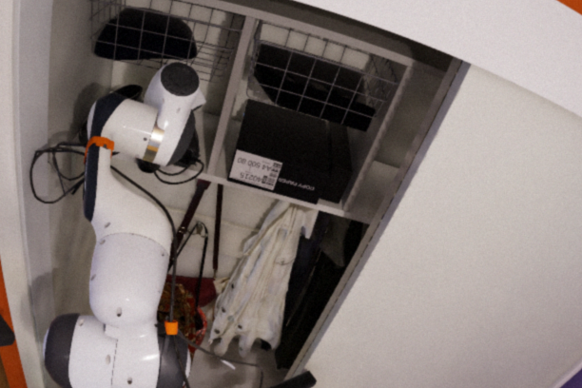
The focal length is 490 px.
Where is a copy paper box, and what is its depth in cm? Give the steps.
Pixel: (272, 164)
Opposite edges: (236, 139), (327, 163)
Apparent size = √((327 − 236)² + (163 − 139)²) = 94 px
Physical size ≈ 22.5 cm
Depth = focal length × physical size / apparent size = 490 × 22.5 / 94 = 117.3 cm
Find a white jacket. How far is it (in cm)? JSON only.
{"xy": [242, 313], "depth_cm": 167.8}
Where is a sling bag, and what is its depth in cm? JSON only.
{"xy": [205, 300], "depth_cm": 184.9}
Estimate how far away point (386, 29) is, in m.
0.58
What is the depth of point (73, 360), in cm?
63.3
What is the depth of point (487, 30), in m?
0.56
